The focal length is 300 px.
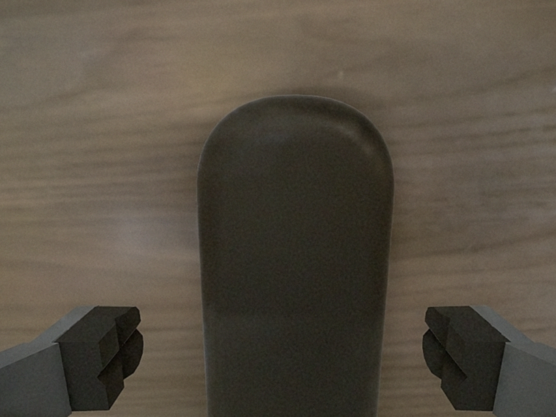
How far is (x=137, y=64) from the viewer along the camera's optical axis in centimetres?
11.4

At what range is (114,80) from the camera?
4.54 inches

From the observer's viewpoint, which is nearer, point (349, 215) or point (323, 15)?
point (349, 215)

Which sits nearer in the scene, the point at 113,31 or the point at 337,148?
the point at 337,148

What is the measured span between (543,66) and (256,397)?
158 millimetres

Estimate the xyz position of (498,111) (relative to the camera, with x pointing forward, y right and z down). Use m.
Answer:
(0.112, 0.085, -0.038)

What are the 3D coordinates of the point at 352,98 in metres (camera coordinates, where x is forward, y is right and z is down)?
(0.113, 0.029, -0.042)

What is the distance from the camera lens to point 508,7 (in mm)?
105

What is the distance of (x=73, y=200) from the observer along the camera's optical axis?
0.410 ft

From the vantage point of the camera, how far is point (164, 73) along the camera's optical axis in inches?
4.49

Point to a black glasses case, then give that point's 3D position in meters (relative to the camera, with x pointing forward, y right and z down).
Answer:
(289, 307), at (0.092, 0.004, 0.031)

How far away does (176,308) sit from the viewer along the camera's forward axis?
133 mm

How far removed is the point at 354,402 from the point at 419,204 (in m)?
0.077

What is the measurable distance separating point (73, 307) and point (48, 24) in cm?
11.5

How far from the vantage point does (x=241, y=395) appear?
9.9 cm

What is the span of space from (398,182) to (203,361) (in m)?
0.117

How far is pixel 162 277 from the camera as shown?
130 mm
